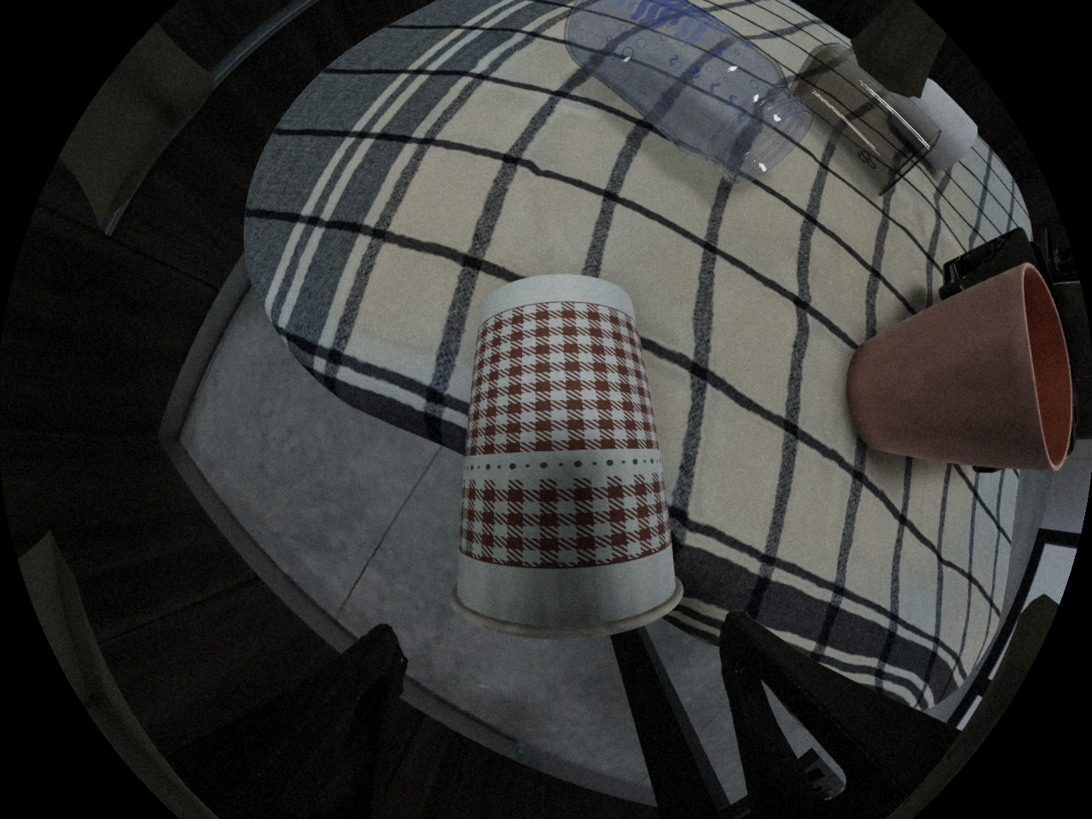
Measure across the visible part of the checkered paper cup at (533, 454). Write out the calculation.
Physical size ≈ 5.4 cm
Edges: (465, 447), (661, 467)
Apparent size = √((661 - 465)² + (467 - 447)²) = 197 px
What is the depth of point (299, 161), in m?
0.163
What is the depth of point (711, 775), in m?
0.195
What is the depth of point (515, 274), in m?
0.153
